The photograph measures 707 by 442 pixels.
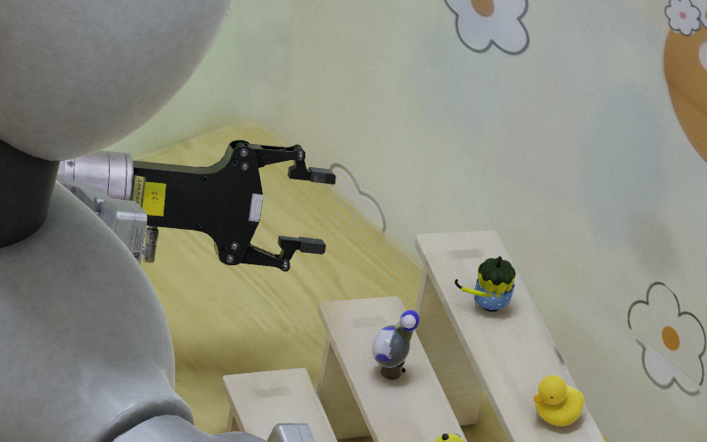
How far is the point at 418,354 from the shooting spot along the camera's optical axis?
3.14 m

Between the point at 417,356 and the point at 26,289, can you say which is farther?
the point at 417,356

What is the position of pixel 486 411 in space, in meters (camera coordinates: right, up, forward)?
(0.101, -0.145, 3.273)

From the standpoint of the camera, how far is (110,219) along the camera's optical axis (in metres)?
3.01

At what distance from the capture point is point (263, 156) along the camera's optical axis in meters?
3.15

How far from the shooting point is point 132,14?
2.39 metres

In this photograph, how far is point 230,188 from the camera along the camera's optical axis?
315.1 centimetres

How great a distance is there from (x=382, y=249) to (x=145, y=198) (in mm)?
324

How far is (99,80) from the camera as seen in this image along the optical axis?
7.910ft

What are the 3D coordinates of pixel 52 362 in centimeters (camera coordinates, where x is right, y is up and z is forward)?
(-17.3, -8.2, 247.8)

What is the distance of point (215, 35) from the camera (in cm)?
246.5

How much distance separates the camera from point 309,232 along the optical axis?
341.7cm

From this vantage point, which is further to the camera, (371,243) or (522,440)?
(371,243)

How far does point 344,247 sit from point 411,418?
353 millimetres

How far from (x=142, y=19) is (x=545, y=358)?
747mm

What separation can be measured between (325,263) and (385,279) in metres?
0.05

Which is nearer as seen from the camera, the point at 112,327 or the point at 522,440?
the point at 112,327
